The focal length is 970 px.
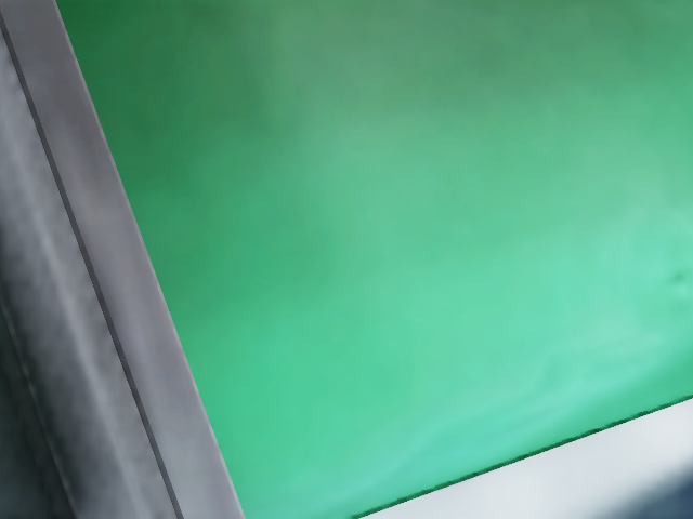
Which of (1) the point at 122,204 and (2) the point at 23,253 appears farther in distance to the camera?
(2) the point at 23,253

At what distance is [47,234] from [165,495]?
2.46 inches

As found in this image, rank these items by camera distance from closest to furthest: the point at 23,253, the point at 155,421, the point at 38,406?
the point at 155,421, the point at 23,253, the point at 38,406

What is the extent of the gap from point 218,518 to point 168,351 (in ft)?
0.115

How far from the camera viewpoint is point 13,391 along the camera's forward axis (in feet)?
0.839

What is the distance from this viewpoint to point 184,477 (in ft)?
0.640

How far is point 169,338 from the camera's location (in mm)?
200

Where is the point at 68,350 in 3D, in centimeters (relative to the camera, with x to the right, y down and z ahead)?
(-6.3, 2.1, 22.0)

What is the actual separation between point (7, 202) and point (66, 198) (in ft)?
0.123

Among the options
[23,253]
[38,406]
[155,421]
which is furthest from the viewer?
[38,406]

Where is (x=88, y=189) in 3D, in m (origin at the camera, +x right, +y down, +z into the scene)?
(-0.053, -0.014, 0.201)

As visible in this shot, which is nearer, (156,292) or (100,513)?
(156,292)

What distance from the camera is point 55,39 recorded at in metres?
0.205

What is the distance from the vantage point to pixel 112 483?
22.0 centimetres

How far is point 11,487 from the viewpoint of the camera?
0.251 metres

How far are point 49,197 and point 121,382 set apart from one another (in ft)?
0.138

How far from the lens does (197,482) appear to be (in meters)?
0.196

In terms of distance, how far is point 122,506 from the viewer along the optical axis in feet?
0.716

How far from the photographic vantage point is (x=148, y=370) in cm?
19.7

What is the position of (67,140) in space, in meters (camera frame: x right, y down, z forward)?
(-0.058, -0.025, 0.201)

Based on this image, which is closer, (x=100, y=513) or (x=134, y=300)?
(x=134, y=300)

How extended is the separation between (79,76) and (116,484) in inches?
3.57

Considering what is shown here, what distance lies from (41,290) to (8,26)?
6.0cm
